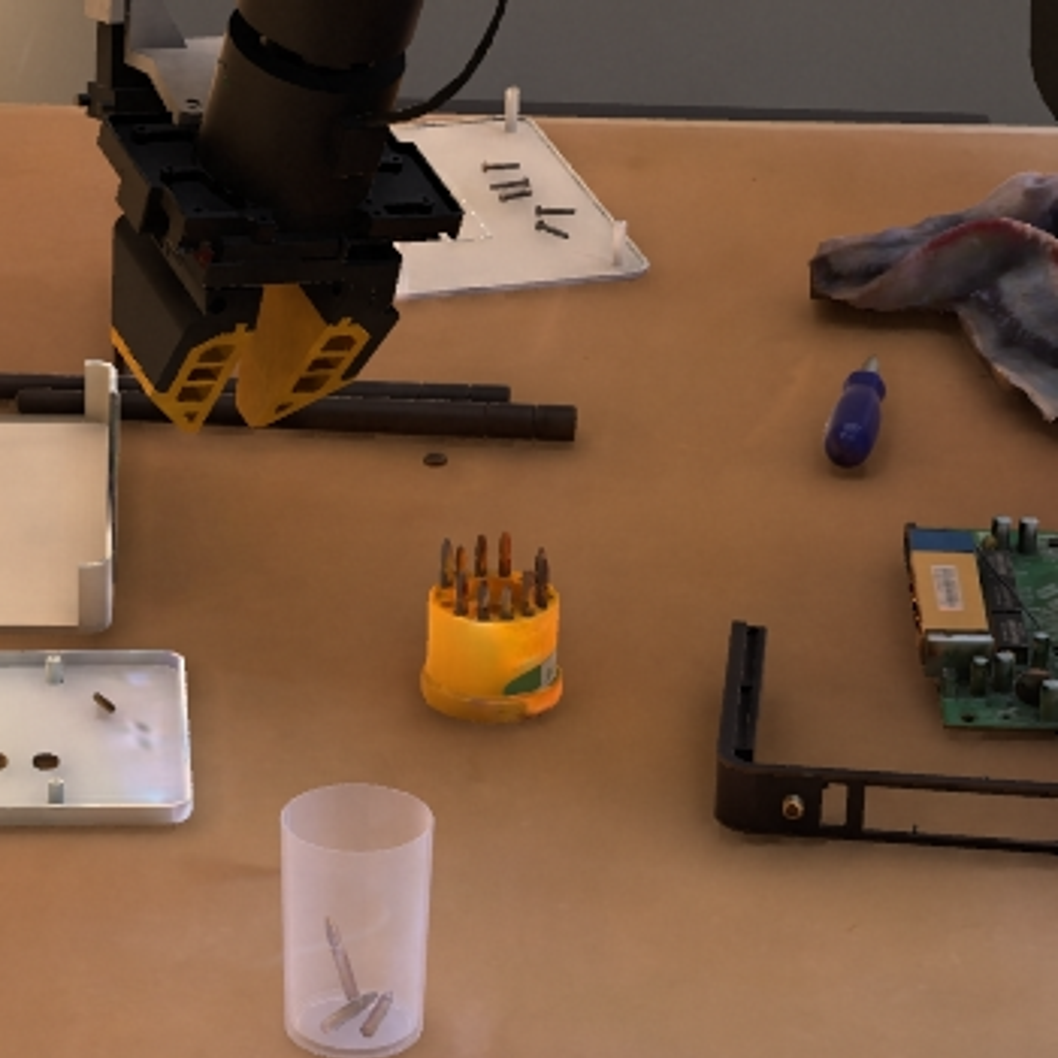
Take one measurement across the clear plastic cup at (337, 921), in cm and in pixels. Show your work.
Real span ≈ 4.2 cm
Edges: (281, 921), (428, 921)
Span in pixels = 428 - 281 = 147 px
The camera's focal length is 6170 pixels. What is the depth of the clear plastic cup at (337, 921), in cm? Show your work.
Distance = focal length · real span / span in pixels = 6170 · 4.2 / 147 = 176.3 cm
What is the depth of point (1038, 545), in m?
2.06
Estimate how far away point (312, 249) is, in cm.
192.6
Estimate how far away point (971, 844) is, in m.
1.87
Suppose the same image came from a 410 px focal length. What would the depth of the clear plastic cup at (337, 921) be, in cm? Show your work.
Distance = focal length · real span / span in pixels = 410 · 4.2 / 147 = 11.7 cm
